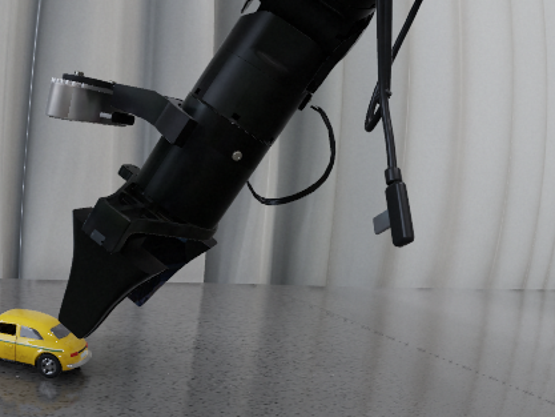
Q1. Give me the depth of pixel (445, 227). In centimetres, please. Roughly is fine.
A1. 107 cm.

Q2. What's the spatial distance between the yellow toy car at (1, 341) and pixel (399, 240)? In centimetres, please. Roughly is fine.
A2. 28 cm.

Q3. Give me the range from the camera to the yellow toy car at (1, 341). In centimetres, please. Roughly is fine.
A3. 31 cm.

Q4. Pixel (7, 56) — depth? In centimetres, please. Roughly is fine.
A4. 60 cm.

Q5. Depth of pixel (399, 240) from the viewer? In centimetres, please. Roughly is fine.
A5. 20 cm.

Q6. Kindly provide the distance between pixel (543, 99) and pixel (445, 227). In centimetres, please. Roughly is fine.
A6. 53 cm.

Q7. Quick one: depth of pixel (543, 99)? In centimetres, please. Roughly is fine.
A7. 125 cm.

